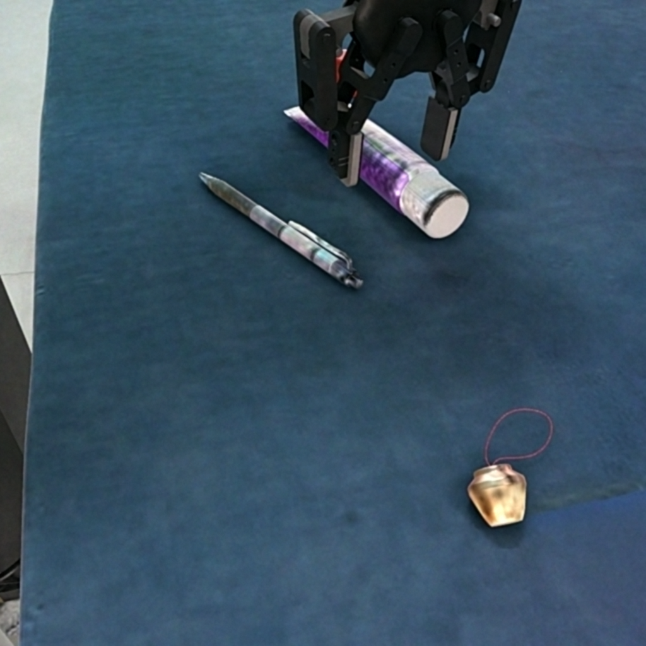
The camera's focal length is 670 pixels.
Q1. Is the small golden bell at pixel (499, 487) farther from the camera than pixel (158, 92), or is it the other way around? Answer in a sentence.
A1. Of the two, the small golden bell at pixel (499, 487) and pixel (158, 92), the farther is pixel (158, 92).

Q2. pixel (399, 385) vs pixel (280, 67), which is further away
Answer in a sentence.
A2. Of pixel (399, 385) and pixel (280, 67), the one with the larger depth is pixel (280, 67).

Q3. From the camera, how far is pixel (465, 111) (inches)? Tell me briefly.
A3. The distance between the lens and pixel (465, 111) is 20.8 inches.

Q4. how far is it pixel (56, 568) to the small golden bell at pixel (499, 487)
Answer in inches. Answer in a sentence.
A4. A string stretched from pixel (56, 568) to the small golden bell at pixel (499, 487) would measure 7.0 inches.

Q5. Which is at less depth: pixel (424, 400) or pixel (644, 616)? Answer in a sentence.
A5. Of pixel (644, 616) and pixel (424, 400), the one nearer the lens is pixel (644, 616).

